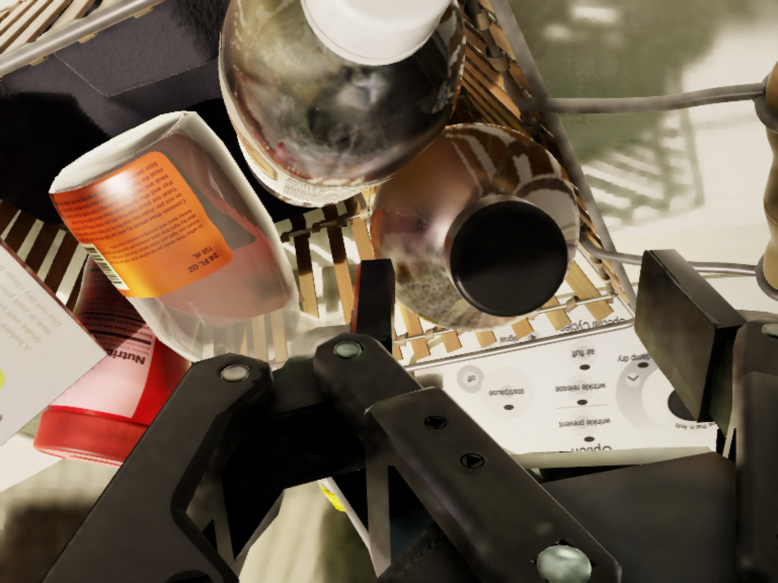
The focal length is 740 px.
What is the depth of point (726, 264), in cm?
25.3
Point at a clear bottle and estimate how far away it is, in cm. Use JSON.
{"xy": [158, 235], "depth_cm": 30.5}
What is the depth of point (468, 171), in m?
0.219
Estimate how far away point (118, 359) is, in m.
0.364
